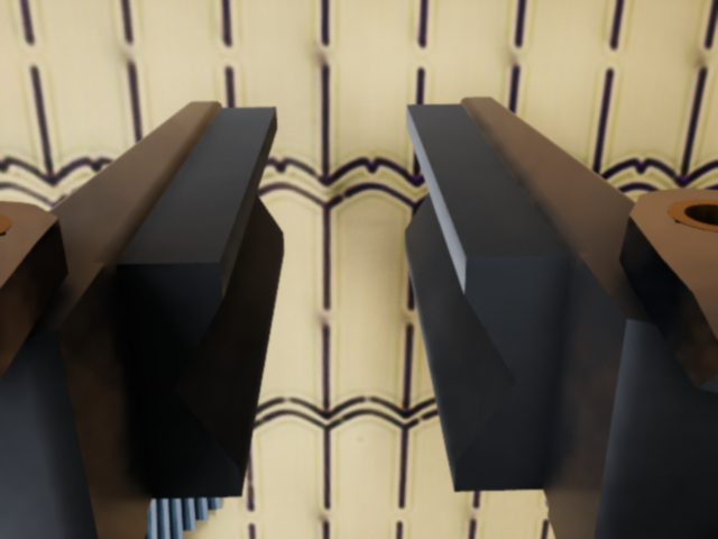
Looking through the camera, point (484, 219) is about 6.2 cm away.
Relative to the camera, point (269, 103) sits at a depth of 13.5 cm.
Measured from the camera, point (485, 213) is 6.3 cm away.
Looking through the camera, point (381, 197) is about 14.3 cm away.
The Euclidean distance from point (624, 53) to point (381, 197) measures 5.0 cm.
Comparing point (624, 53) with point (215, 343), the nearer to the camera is point (215, 343).
